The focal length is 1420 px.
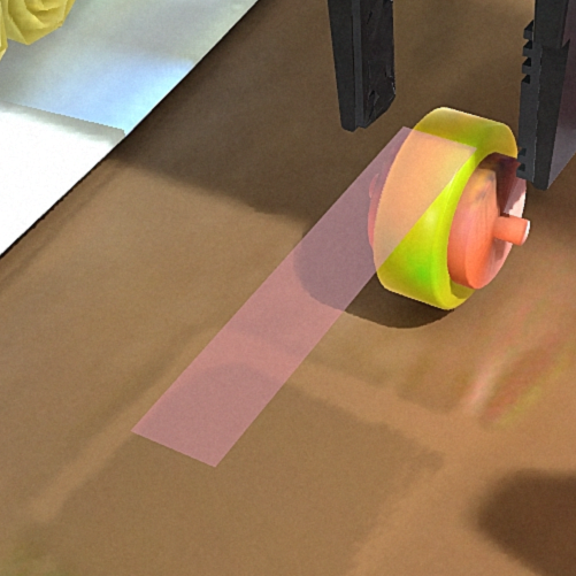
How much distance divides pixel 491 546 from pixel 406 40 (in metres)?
0.193

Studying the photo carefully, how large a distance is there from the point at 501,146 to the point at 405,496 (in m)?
0.083

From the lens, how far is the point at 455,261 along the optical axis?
1.015ft

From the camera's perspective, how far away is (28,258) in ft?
1.181

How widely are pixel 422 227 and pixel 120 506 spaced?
0.282 feet

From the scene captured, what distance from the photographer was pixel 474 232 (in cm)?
30.6

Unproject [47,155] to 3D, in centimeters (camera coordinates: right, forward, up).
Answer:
(-6.3, 38.0, 3.5)

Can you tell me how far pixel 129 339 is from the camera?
13.15 inches

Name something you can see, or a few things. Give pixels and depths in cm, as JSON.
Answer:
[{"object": "yellow tape roll", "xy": [459, 240], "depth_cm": 30.6}]

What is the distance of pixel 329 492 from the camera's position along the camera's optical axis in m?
0.294

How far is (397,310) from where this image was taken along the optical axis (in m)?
0.335

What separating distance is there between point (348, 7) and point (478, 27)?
0.139 m

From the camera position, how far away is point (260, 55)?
1.397ft

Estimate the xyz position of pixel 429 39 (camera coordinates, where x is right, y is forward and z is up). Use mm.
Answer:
(42, 426, 75)

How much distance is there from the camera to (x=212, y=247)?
358mm
